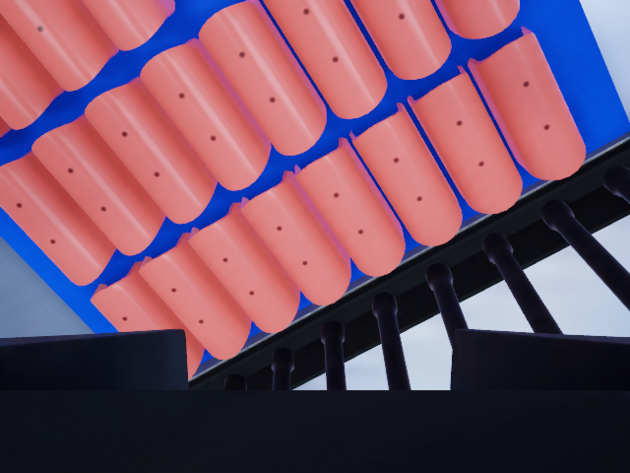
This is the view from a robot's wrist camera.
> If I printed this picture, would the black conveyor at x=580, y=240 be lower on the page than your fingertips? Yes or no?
no
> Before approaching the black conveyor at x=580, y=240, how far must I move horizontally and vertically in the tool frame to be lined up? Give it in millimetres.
right by 140, then down by 30
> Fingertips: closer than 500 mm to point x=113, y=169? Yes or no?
yes
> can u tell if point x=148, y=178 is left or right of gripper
left
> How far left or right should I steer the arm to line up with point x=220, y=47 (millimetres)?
left by 45
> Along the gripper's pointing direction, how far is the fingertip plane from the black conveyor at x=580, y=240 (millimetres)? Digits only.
208
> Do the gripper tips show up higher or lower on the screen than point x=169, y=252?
lower
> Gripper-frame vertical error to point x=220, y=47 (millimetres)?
up by 68
